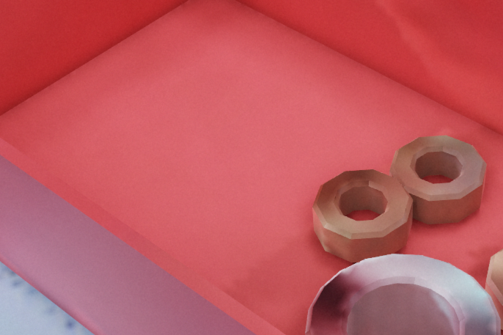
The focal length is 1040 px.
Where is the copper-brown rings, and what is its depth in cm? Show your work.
Pixel: (420, 155)
Endpoints: (317, 236), (483, 159)
Size in pixels = √((483 - 317)² + (236 - 159)²) = 183 px
True size ≈ 4.5 cm
Distance = focal length × true size / size in pixels = 1040 × 4.5 / 183 = 25.6 cm
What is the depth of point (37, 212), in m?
0.204
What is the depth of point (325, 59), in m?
0.299
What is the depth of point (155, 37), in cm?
30.8
